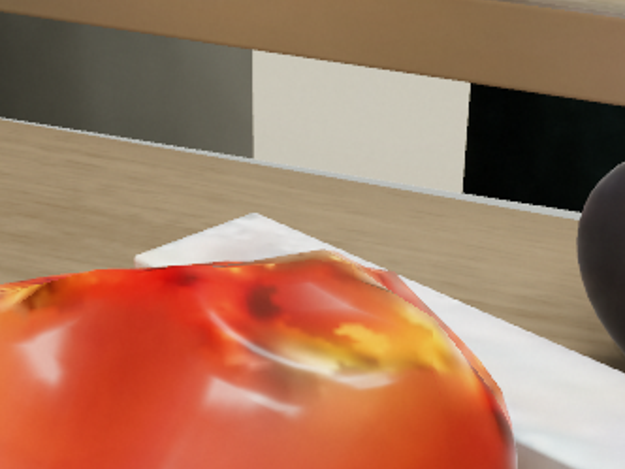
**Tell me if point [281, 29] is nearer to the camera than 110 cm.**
Yes

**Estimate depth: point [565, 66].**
66.0 cm

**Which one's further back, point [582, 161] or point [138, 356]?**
Point [582, 161]

